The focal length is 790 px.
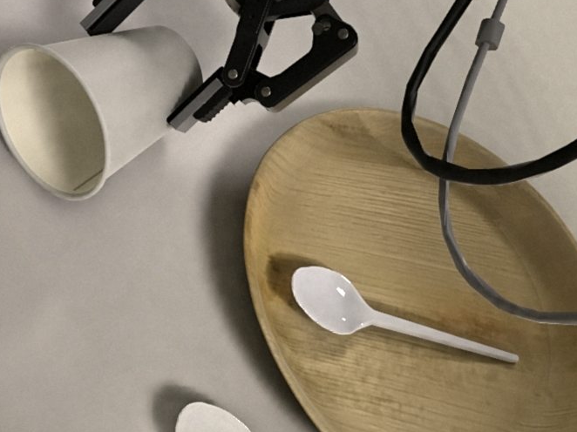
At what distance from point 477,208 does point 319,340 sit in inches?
6.66

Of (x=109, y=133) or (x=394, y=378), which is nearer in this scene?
(x=109, y=133)

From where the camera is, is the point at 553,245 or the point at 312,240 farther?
the point at 553,245

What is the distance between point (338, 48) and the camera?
0.394 metres

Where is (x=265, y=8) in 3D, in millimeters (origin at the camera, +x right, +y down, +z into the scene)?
(-12, -103, 393)

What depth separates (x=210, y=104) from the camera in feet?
1.329

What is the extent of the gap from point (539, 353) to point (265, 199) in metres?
0.204

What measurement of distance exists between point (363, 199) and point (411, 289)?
64 mm

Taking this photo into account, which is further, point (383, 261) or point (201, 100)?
point (383, 261)

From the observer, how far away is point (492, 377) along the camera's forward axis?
0.479m

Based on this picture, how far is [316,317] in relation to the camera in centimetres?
43.4

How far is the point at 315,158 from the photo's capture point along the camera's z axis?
49.3cm

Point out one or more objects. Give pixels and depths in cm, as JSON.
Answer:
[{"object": "white cup", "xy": [122, 96], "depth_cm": 37.3}]

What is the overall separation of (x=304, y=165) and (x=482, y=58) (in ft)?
0.640

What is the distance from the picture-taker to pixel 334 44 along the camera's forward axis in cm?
39.4

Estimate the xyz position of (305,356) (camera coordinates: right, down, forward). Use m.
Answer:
(0.009, 0.076, 0.428)

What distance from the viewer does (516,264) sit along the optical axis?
0.533 m

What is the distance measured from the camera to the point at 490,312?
0.503 m
